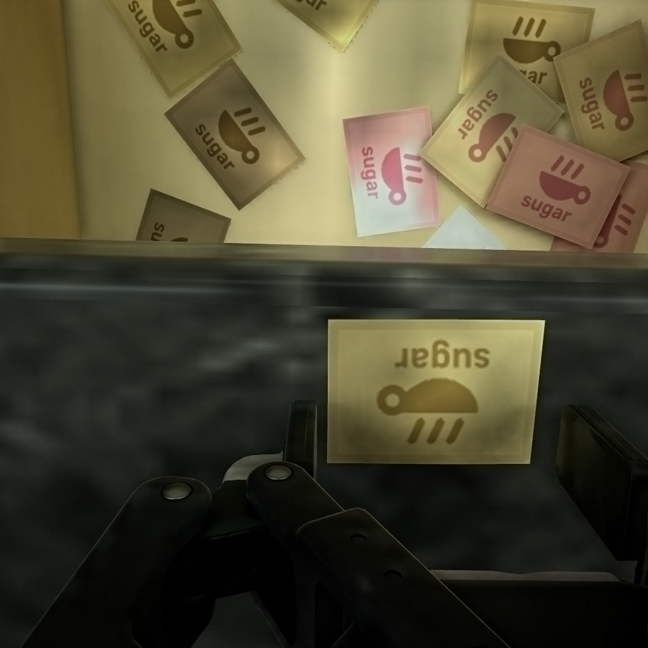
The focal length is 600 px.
Input: Tell me how wide the brown packet at (209, 123) is.
A. 1.6 inches B. 2.3 inches
Output: B. 2.3 inches
